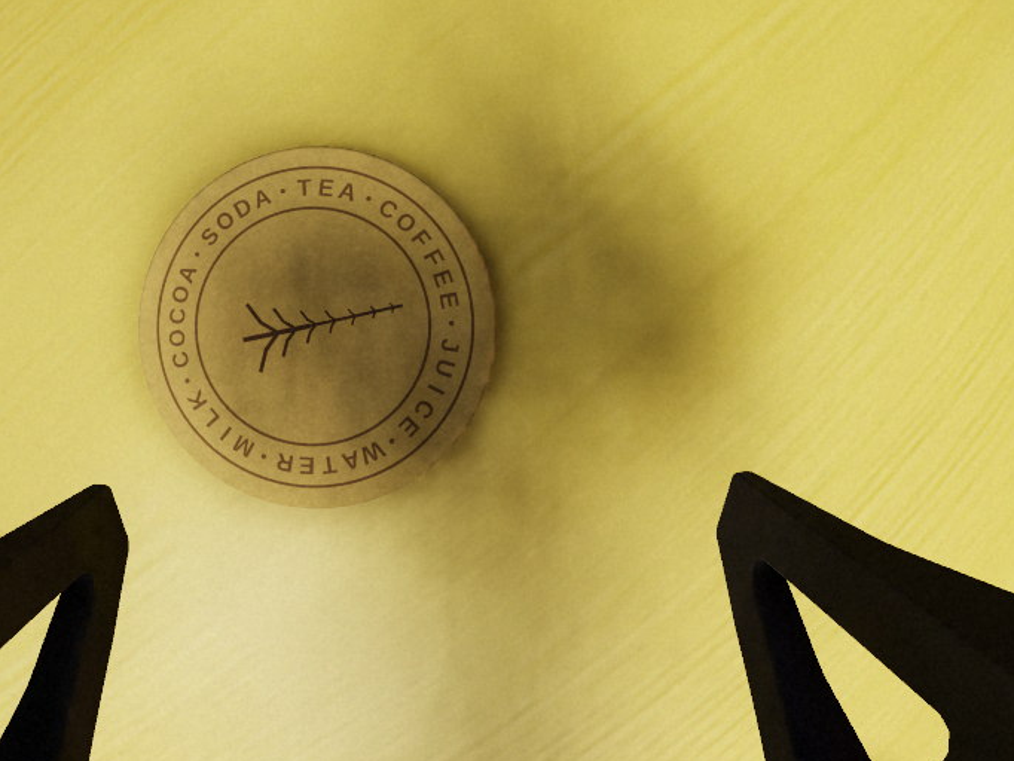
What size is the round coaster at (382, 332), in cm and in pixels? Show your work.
Actual span ≈ 9.7 cm
Opposite edges: (317, 146), (317, 508)
Span in the image = 508 - 146 = 362 px
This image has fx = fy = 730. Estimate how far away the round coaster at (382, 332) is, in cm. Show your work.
Depth = focal length · actual span / span in the image = 730 · 9.7 / 362 = 19.6 cm
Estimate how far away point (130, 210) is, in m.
0.199
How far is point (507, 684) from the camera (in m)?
0.184
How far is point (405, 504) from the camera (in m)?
0.190
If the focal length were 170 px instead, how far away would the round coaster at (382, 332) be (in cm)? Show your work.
Depth = focal length · actual span / span in the image = 170 · 9.7 / 362 = 4.6 cm
